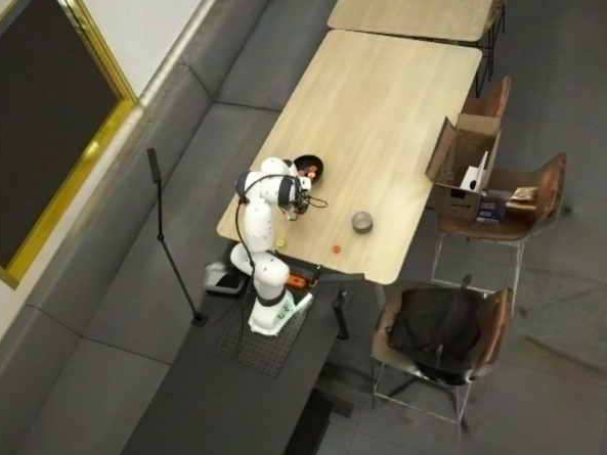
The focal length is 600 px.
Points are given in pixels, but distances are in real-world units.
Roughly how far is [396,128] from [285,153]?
0.584 metres

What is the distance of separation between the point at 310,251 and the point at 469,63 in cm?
138.0

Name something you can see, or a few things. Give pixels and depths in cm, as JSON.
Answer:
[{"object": "black bowl", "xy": [300, 163], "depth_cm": 300.6}, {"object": "carton", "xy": [466, 207], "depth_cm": 290.8}, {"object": "seat", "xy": [486, 349], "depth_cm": 244.4}, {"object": "bag", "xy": [435, 339], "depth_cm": 249.3}]

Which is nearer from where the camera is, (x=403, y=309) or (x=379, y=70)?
(x=403, y=309)

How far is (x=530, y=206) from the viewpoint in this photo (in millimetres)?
2733

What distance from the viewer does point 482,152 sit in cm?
304.8

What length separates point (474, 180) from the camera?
2830 mm

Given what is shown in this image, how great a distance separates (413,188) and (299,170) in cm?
57.3

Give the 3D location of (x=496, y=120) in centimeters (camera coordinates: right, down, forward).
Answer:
(92.1, -51.2, 286.2)

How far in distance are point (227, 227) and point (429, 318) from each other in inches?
40.91

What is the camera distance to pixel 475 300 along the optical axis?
255.6 cm

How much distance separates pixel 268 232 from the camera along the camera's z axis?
2180 mm

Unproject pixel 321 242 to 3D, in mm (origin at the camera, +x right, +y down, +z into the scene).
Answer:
(85, 71, 2771)

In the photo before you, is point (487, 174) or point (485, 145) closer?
point (487, 174)

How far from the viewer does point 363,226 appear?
2778mm

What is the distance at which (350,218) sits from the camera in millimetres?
2816

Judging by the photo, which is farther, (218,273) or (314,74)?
(314,74)

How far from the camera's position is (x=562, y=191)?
270.9cm
